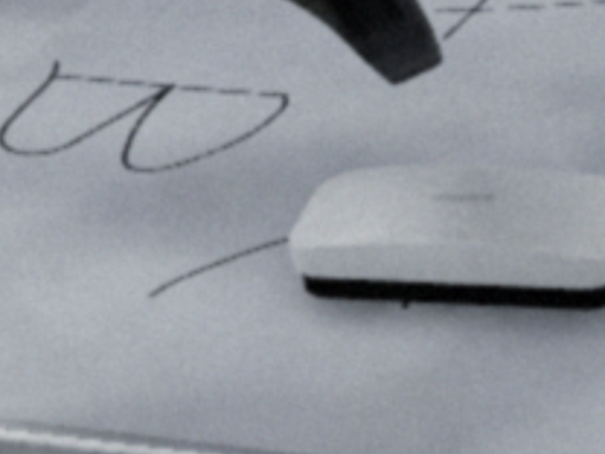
If you measured straight from the white eraser at (x=469, y=213) to the spot at (x=175, y=414) with a ruler, what would you get? No need to be exact.
=> They're about 14 cm apart.
Find the distance between the spot at (x=472, y=126) and the camera. No need to be exact.
=> I'd say 205 cm.
What's the distance to the white eraser at (x=469, y=213) from the camera position? No need to be exact.
=> Looks like 192 cm.
The spot at (x=443, y=286) to the spot at (x=213, y=388), how far? No need to be exact.
=> Somewhere around 10 cm.
